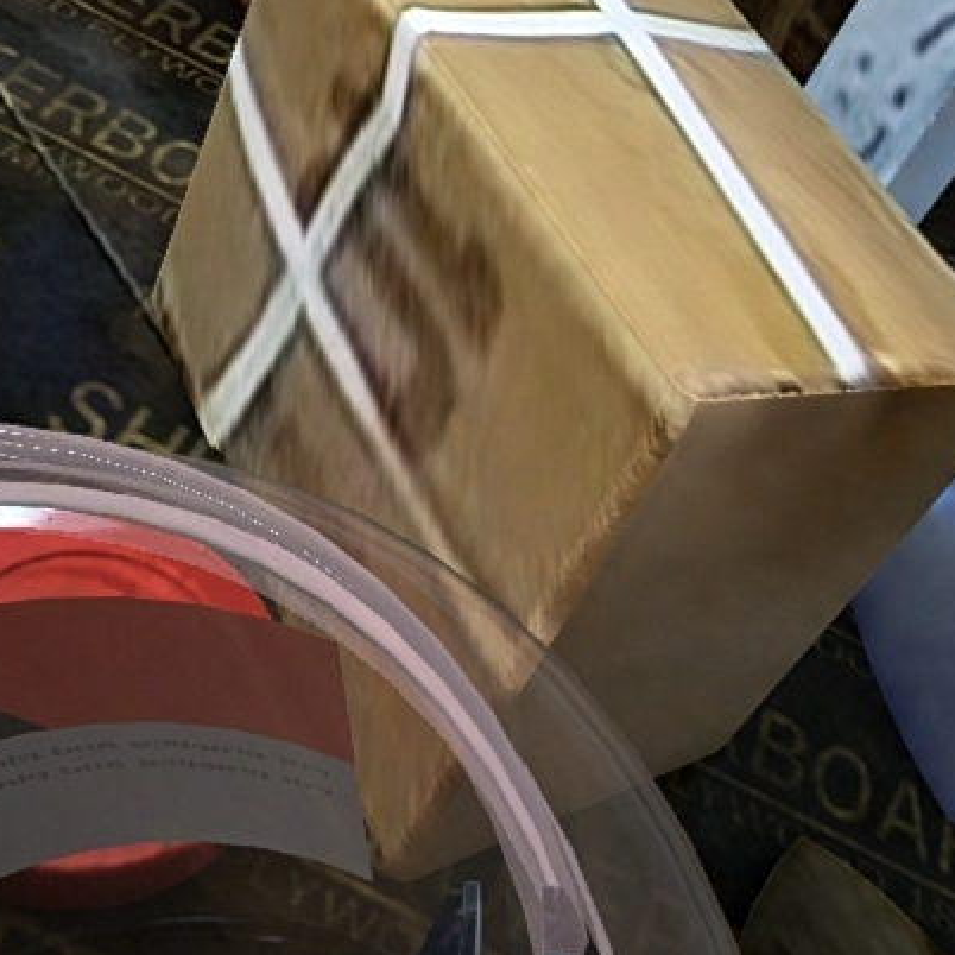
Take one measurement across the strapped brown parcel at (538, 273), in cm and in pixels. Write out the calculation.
True size ≈ 27.1 cm
Edges: (247, 19), (876, 567)
Apparent size = √((876 - 247)² + (567 - 19)²) = 834 px
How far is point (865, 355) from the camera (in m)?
0.403
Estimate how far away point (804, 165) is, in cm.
46.3
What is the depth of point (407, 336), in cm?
45.4
